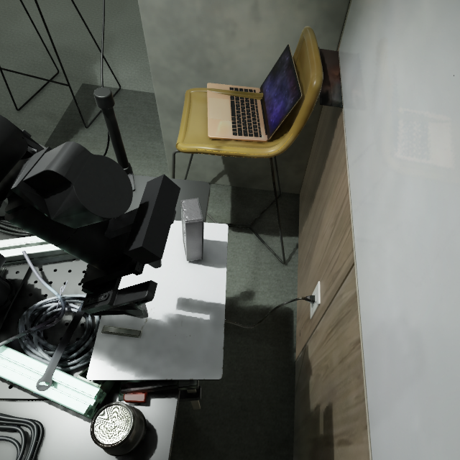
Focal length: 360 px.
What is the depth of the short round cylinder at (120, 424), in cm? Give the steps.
Physical size ~ 7.6 cm
Endpoints: (101, 448), (135, 407)
Size in the image = sqrt((135 - 101)**2 + (448 - 407)**2) = 53 px
Depth = focal length * physical size / size in the image = 360 * 7.6 / 53 = 51.6 cm
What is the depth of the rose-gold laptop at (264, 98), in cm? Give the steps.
Physical size ~ 34.3 cm
Endpoints: (207, 126), (298, 82)
Size in the image = sqrt((298 - 207)**2 + (126 - 82)**2) = 101 px
Depth = focal length * physical size / size in the image = 360 * 34.3 / 101 = 122.3 cm
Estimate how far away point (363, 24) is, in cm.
104.0
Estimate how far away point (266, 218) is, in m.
2.00
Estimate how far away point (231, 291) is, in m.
1.73
